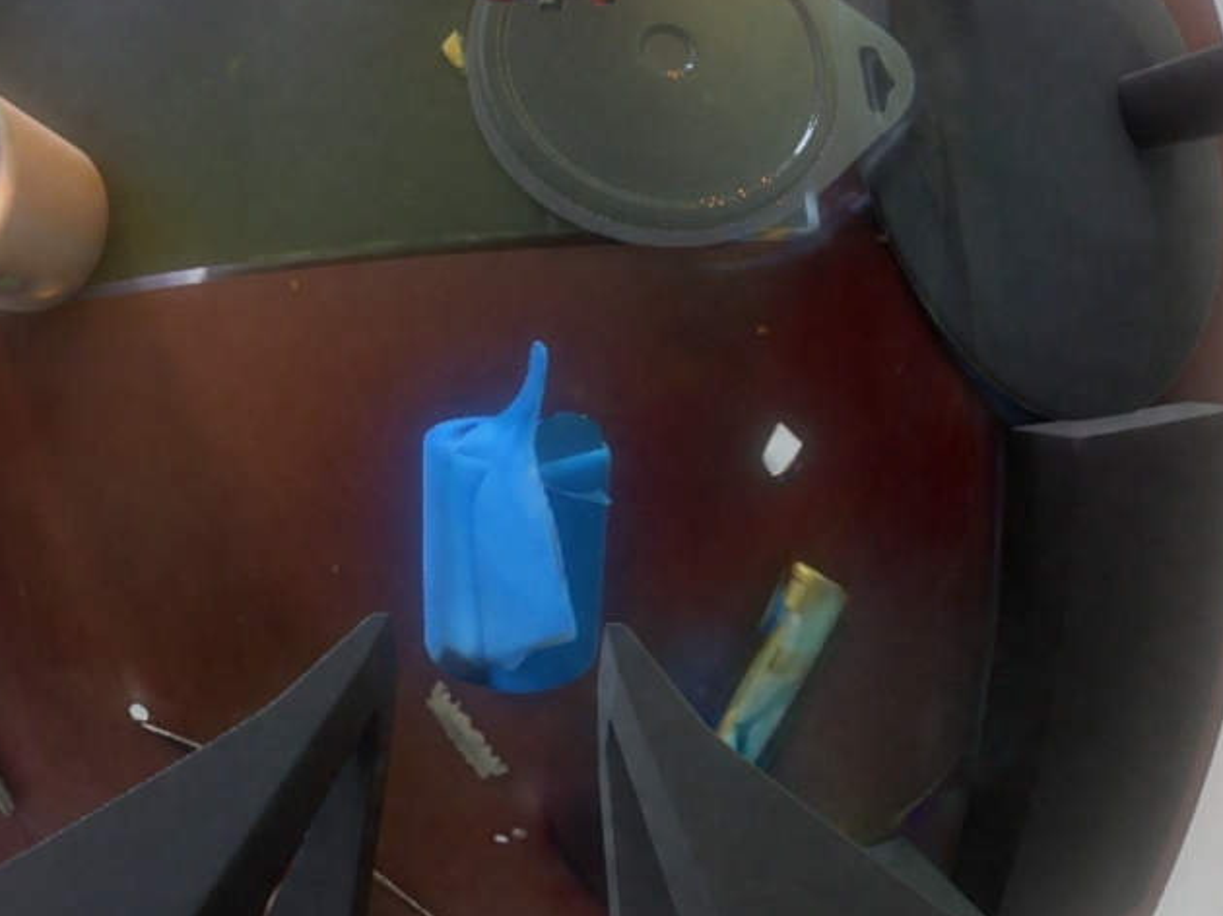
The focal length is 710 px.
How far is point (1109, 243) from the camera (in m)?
0.225
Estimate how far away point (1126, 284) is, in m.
0.231
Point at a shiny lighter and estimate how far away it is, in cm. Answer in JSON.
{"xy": [818, 608], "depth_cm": 22.5}
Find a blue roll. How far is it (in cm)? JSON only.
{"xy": [507, 600], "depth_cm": 16.0}
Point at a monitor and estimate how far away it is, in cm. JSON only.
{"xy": [1062, 88], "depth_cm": 21.4}
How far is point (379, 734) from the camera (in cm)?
9.4
